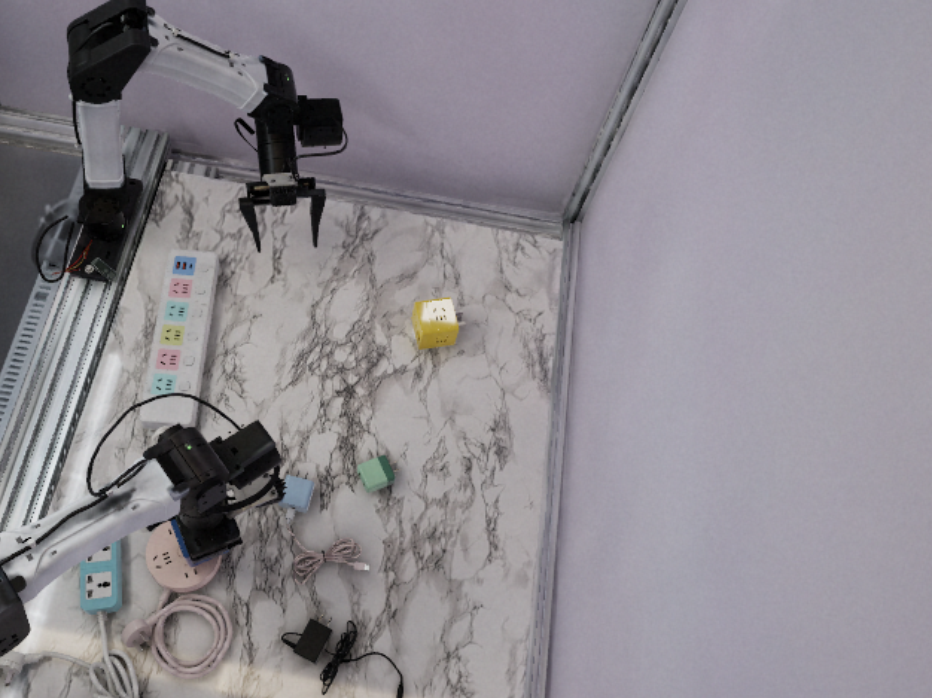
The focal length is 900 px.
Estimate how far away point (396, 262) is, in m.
1.500
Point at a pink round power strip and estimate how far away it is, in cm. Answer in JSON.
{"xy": [182, 575], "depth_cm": 122.2}
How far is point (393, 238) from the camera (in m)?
1.520
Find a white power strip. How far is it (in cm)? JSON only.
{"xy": [177, 359], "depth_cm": 136.0}
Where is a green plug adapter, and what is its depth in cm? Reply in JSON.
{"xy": [375, 468], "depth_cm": 131.0}
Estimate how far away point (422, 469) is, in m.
1.343
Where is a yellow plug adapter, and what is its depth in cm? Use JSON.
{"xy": [439, 319], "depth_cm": 138.9}
